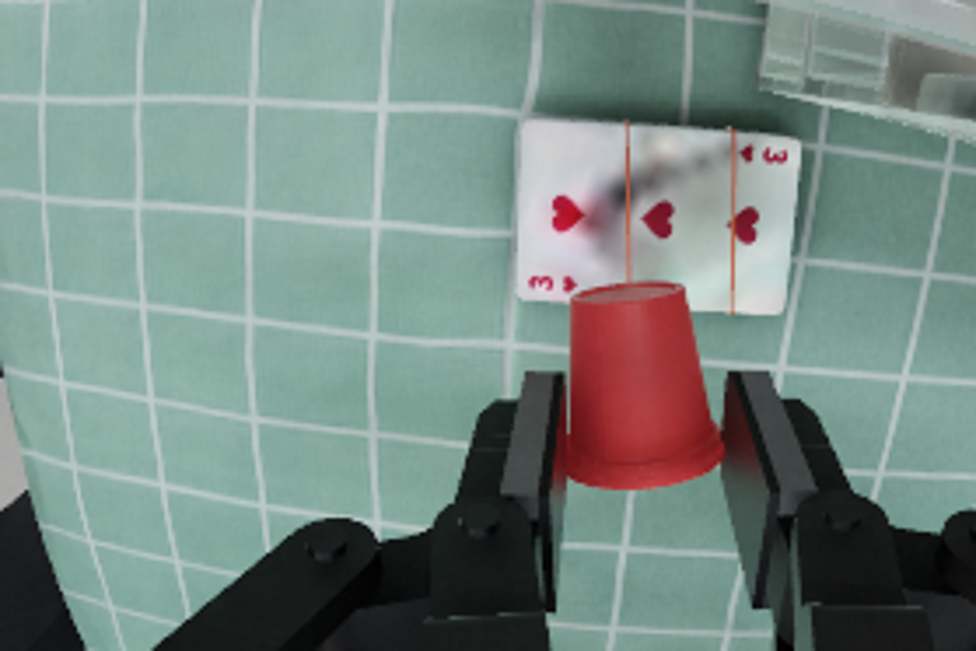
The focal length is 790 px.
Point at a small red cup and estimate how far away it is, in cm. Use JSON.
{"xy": [634, 376], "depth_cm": 12.6}
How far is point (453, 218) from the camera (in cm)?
24.9
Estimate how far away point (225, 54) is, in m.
0.234
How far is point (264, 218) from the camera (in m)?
0.249
